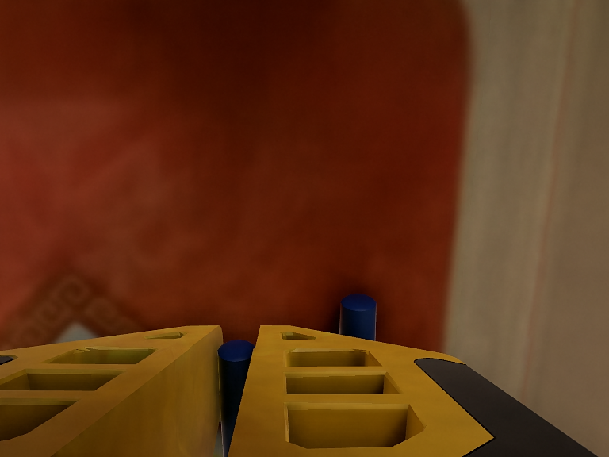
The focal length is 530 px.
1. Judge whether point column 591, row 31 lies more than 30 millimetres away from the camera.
Yes
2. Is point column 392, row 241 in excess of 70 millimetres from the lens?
Yes
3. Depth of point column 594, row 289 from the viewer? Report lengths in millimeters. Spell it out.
Eighty-seven millimetres
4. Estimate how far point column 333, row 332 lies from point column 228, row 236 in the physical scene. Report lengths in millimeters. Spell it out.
Twenty-eight millimetres
